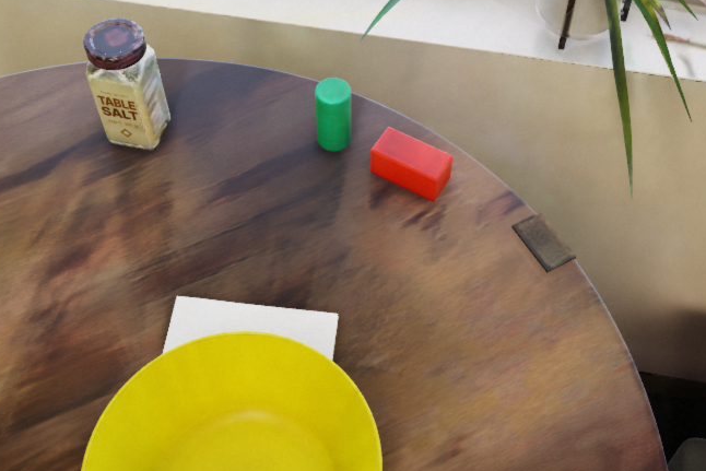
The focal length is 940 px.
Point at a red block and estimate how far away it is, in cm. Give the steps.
Pixel: (397, 154)
Edge pixels: (373, 146), (447, 181)
Span in the image = sqrt((447 - 373)^2 + (181 - 146)^2) = 82 px
Physical span: about 6.6 cm
Distance = focal length * physical span / span in the image = 940 * 6.6 / 82 = 75.7 cm
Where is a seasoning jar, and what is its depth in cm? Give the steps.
Pixel: (124, 114)
Edge pixels: (98, 112), (164, 93)
Span in the image = sqrt((164 - 98)^2 + (112 - 93)^2) = 69 px
Physical span: about 5.4 cm
Distance = focal length * physical span / span in the image = 940 * 5.4 / 69 = 73.6 cm
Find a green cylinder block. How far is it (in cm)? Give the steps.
Pixel: (329, 124)
Edge pixels: (315, 114), (350, 114)
Span in the image = 350 - 315 = 35 px
Physical span: about 2.8 cm
Distance = focal length * physical span / span in the image = 940 * 2.8 / 35 = 75.2 cm
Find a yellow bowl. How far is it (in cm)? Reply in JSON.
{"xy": [242, 451], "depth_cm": 61.5}
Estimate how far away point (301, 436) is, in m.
0.621
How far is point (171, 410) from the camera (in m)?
0.603
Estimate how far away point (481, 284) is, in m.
0.704
